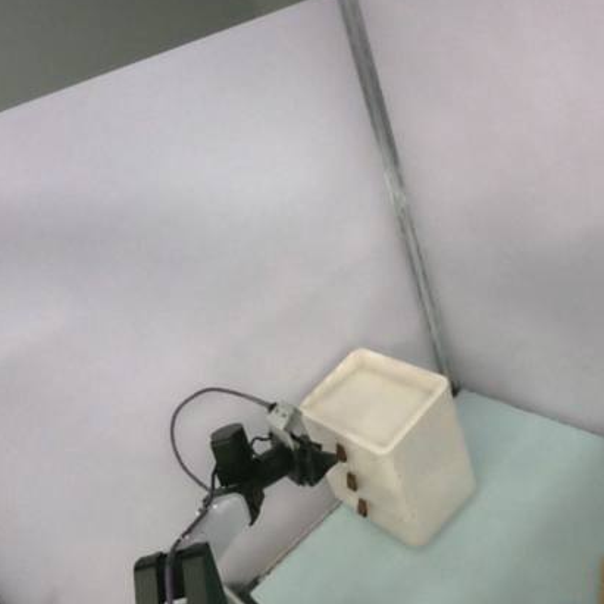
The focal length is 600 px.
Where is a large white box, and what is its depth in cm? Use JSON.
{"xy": [400, 493], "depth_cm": 108.1}
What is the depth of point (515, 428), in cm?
135.1
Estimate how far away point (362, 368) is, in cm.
129.1
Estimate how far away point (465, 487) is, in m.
1.201
